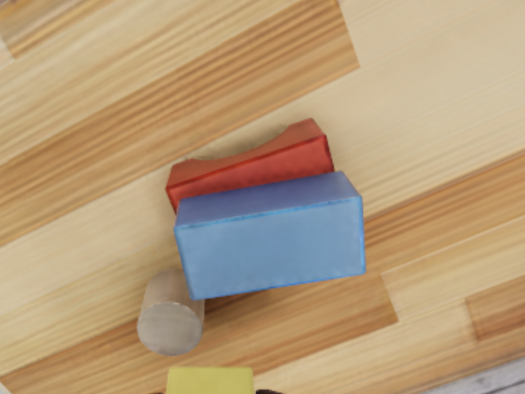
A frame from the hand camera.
Operator: Is the blue block at 328,244 small enough across to fit a 2 centimeters opening? True or false?
Robot: false
Operator: Can u tell how long the blue block at 328,244 is
Report lengths in cm. Round it.
Robot: 6 centimeters
Operator: How far are the blue block at 328,244 and the cylinder at 169,316 from each other (cm)? Round it.
Robot: 8 centimeters
Operator: which is nearer, the cylinder or the red arch block at 272,160
Robot: the red arch block
